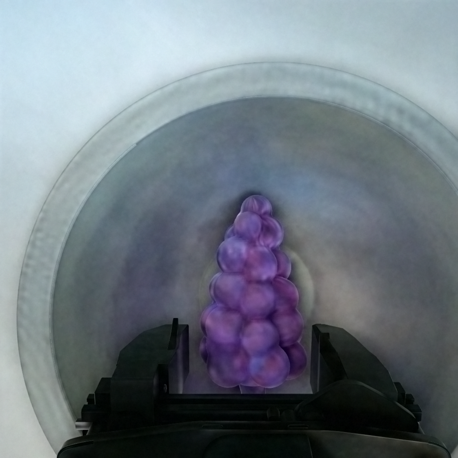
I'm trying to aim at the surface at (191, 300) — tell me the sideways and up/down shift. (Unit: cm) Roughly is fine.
left: 2 centimeters / up: 1 centimeter
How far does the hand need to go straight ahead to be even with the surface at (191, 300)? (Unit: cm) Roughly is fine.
3 centimeters
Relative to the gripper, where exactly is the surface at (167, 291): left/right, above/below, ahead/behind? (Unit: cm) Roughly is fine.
left: 3 centimeters / up: 1 centimeter / forward: 2 centimeters
